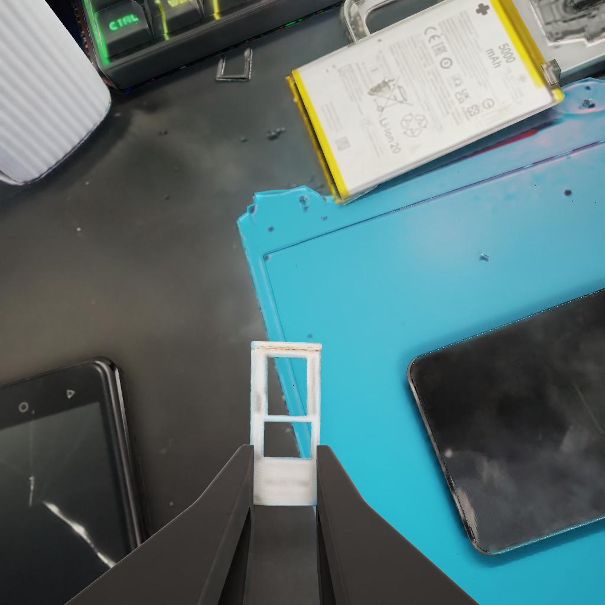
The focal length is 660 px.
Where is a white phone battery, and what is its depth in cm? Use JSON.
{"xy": [444, 51], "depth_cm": 27.9}
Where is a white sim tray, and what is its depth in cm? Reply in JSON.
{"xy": [287, 475], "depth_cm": 15.2}
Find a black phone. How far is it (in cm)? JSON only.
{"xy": [428, 430], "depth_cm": 24.4}
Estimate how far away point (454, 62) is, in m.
0.277
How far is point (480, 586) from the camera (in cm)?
23.8
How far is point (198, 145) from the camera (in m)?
0.302
